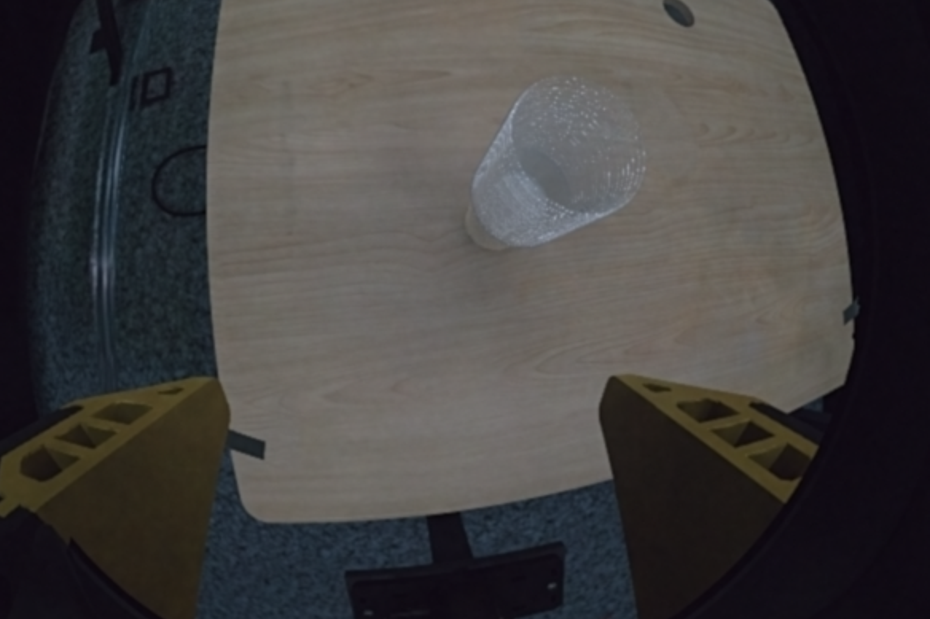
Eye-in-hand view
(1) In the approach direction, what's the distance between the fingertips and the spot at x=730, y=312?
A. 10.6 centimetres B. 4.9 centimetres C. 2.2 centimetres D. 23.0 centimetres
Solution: D
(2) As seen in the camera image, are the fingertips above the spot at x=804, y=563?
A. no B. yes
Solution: B
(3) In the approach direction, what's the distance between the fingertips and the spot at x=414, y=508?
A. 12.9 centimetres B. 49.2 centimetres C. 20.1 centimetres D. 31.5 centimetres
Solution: A
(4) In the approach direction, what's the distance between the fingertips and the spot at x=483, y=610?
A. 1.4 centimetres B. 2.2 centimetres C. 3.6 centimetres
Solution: C
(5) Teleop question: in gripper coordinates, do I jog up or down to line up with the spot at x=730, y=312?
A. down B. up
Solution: A
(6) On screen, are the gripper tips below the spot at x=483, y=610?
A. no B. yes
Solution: A
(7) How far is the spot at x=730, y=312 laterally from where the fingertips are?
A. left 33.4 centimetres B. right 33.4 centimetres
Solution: B
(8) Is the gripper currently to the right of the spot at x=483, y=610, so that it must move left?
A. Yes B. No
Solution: B
